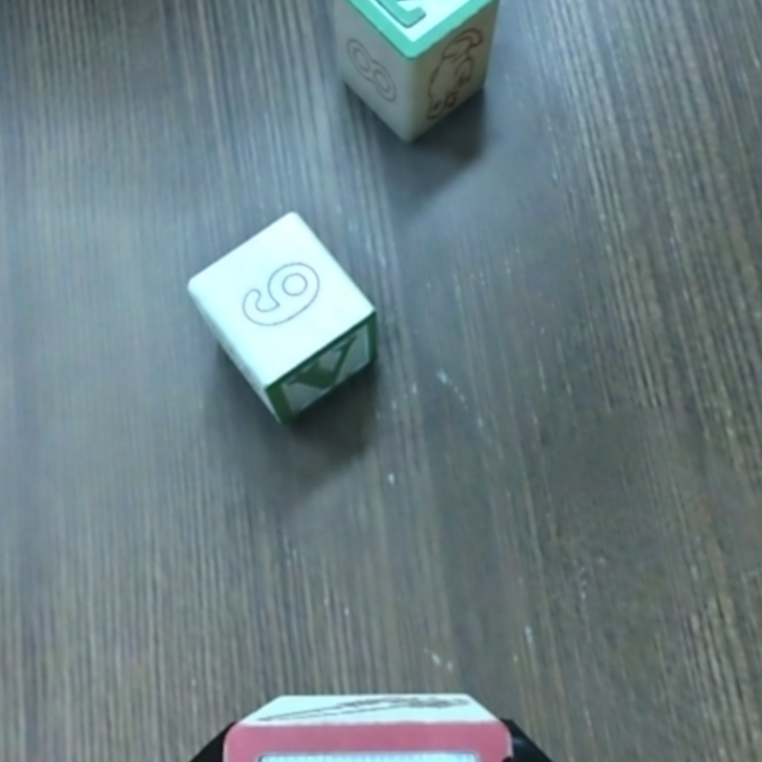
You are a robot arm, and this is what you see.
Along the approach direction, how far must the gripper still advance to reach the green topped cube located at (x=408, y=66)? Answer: 12.2 centimetres.
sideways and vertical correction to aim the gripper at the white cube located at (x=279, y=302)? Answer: Left 2.1 centimetres, then up 4.5 centimetres.
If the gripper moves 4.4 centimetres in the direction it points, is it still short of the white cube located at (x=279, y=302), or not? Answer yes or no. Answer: Yes.
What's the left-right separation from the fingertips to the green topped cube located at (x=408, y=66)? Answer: Right 0.8 centimetres.
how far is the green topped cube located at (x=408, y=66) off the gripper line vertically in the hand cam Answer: Up 9.4 centimetres.
